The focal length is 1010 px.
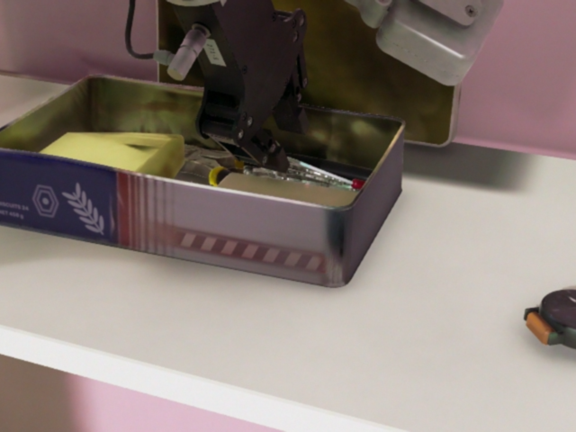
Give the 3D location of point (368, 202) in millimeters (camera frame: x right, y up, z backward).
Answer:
(44, 8, -553)

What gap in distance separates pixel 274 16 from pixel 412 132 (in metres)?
0.205

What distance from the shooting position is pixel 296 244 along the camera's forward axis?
1.741 ft

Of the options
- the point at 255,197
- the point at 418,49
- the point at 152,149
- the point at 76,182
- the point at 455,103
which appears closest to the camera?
the point at 418,49

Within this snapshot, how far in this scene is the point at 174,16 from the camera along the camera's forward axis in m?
0.736

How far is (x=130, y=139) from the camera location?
2.065 feet

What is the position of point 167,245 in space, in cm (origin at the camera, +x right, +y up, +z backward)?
(-6.6, -1.6, -55.8)

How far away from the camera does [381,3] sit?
0.415m

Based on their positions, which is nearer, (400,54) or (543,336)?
(400,54)

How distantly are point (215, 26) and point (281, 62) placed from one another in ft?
0.231

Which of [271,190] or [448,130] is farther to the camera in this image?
[448,130]

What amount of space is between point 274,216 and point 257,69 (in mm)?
77

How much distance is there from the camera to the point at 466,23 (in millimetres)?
418

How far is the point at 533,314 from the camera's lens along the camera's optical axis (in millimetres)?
488

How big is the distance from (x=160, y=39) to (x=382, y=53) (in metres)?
0.169

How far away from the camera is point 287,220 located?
0.526 metres

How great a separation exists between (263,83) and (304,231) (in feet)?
0.269

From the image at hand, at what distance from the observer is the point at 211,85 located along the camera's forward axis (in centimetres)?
52.7

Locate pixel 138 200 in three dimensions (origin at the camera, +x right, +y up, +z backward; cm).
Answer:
(-8.2, 0.9, -55.3)

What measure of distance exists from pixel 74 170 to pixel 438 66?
22.9 centimetres

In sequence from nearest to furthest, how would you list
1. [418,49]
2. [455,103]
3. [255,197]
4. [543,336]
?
[418,49] < [543,336] < [255,197] < [455,103]

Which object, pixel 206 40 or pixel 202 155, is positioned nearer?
pixel 206 40

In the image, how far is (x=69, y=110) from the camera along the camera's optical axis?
0.671m
